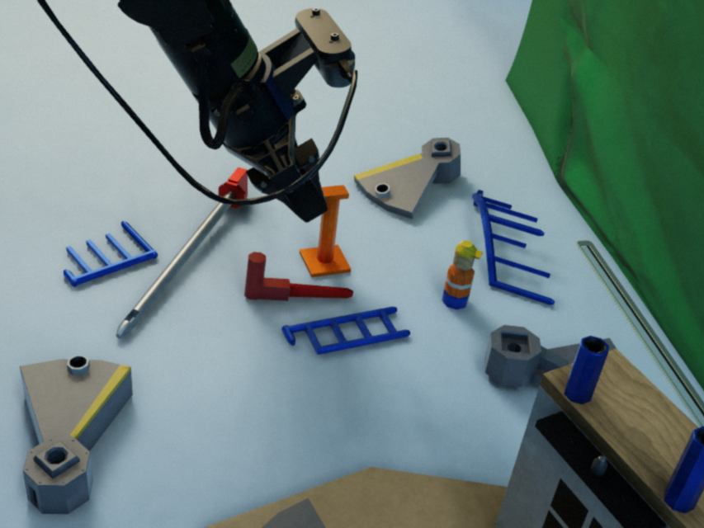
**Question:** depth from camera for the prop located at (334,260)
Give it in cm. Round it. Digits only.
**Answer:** 81

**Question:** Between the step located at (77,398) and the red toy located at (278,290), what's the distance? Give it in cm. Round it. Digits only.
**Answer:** 20

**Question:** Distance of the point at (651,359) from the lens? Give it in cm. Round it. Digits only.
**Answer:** 75

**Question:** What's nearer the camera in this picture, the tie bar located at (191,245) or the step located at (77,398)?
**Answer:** step

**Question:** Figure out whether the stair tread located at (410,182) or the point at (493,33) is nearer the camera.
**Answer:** stair tread located at (410,182)

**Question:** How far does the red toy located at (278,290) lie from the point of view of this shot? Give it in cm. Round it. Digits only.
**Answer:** 76

